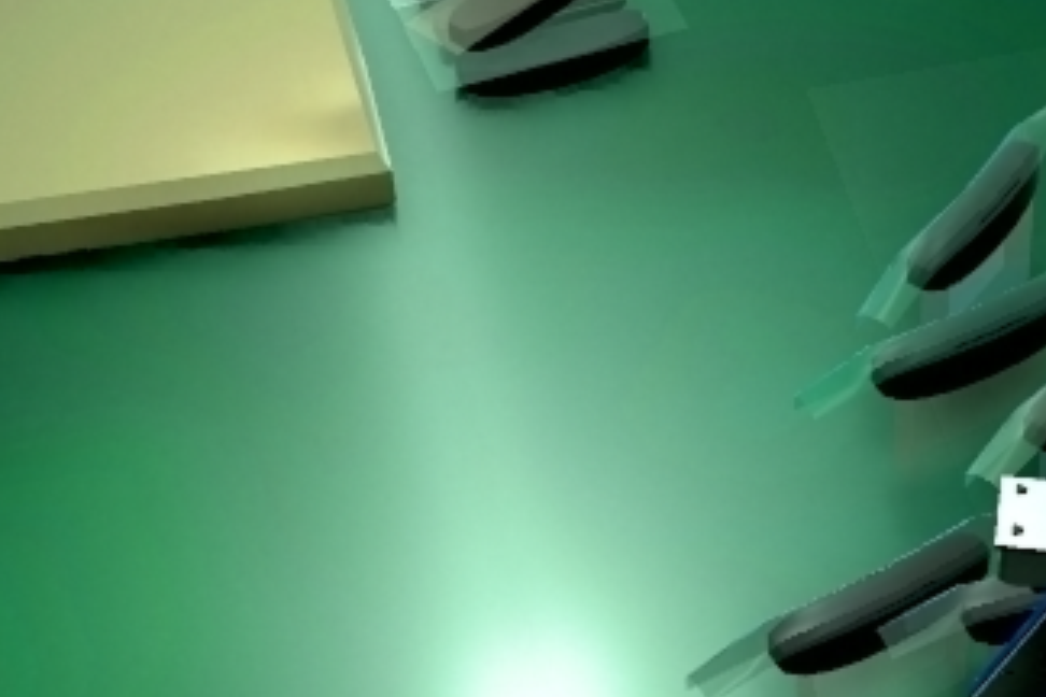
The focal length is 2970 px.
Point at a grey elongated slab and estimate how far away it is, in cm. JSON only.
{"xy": [585, 33], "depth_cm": 126.3}
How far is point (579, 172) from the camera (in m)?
1.232
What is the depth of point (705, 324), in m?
1.169
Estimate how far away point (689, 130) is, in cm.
124.7
